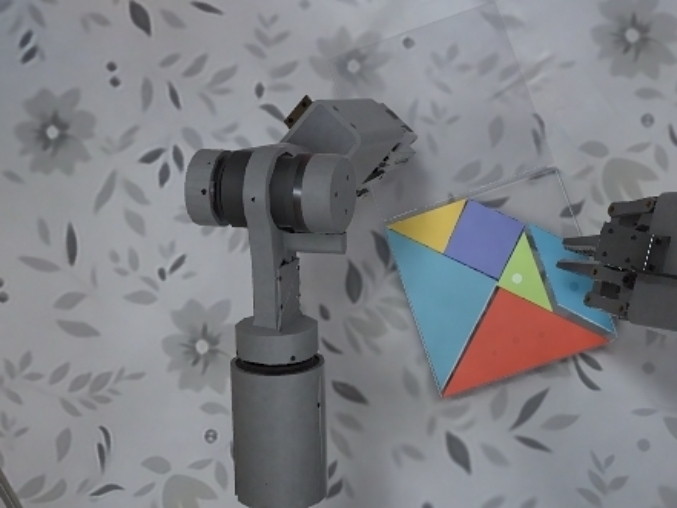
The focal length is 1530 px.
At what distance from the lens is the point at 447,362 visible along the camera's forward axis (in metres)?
1.187

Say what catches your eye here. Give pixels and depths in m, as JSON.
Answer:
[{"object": "light blue large triangle", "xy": [444, 292], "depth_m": 1.197}, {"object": "yellow small triangle", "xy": [427, 229], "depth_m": 1.208}, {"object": "clear tangram tray", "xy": [445, 68], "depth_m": 1.236}, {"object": "red large triangle", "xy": [515, 329], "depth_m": 1.184}, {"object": "green small triangle", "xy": [521, 280], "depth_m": 1.191}]

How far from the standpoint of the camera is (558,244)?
1.192m

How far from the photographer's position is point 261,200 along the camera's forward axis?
2.870ft

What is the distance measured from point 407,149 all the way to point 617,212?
19.0cm

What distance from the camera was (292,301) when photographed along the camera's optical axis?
0.914 meters

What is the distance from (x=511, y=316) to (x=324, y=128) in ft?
0.842

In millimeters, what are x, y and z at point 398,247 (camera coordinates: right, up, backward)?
(47, 5, -1209)

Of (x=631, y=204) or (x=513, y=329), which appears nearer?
(x=631, y=204)

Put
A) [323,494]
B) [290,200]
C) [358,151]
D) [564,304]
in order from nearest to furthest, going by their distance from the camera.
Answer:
[290,200]
[323,494]
[358,151]
[564,304]

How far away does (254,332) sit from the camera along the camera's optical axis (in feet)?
2.952

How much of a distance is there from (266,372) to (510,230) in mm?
349

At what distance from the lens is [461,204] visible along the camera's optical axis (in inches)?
47.56

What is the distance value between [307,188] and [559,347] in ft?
1.239

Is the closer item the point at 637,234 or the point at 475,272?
the point at 637,234

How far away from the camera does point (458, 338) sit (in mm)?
1189

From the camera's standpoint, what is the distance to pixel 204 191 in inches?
35.06

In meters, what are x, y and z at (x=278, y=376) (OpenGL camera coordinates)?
(-0.035, -0.072, -0.897)
